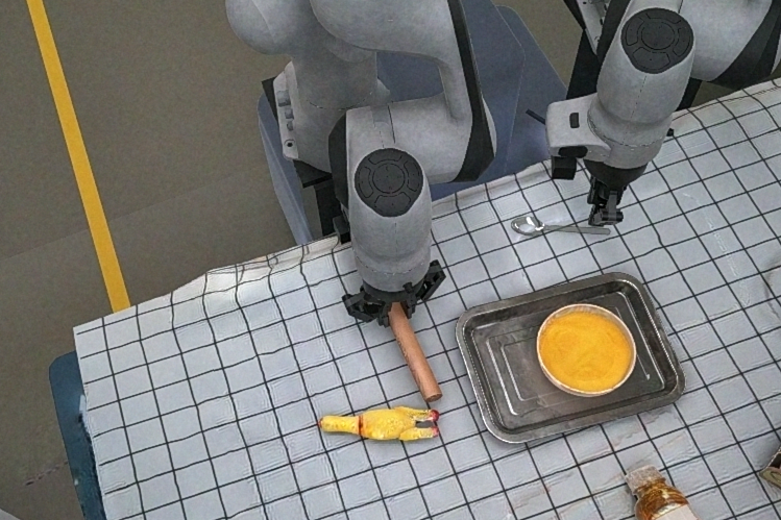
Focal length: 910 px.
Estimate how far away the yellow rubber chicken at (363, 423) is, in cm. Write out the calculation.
Physical size ~ 12.2 cm
Endpoints: (318, 423), (415, 423)
Size in the image = 415 - 318 = 97 px
Depth = focal length * physical size / size in the image = 910 * 12.2 / 97 = 114.5 cm
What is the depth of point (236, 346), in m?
1.22
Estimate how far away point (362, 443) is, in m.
1.14
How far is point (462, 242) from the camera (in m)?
1.26
